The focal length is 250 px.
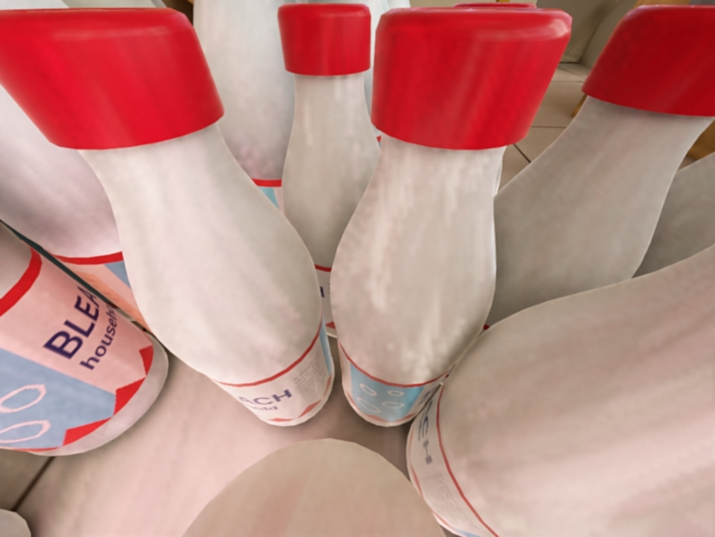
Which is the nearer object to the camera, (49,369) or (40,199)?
(40,199)

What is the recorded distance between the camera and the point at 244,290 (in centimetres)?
6.1

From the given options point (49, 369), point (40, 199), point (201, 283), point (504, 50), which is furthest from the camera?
point (49, 369)

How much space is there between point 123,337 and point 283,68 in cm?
15.7

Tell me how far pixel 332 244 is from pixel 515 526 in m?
0.096

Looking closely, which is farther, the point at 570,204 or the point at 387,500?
the point at 570,204

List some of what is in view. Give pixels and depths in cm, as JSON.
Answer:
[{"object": "white bottle", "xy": [187, 191], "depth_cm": 4.9}]

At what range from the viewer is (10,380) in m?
0.090

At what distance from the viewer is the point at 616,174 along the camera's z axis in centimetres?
6.0

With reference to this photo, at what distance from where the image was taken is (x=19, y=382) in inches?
3.64

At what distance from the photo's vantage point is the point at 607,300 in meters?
0.040

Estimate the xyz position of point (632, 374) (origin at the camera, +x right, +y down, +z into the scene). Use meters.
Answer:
(0.036, 0.014, 0.032)

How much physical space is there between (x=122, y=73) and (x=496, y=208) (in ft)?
0.316

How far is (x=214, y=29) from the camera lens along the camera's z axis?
101mm

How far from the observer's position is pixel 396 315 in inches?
2.37

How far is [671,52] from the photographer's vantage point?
0.046 metres

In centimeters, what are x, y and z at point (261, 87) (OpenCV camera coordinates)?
(-4.2, -8.0, 10.9)

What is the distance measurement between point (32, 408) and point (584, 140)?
0.697ft
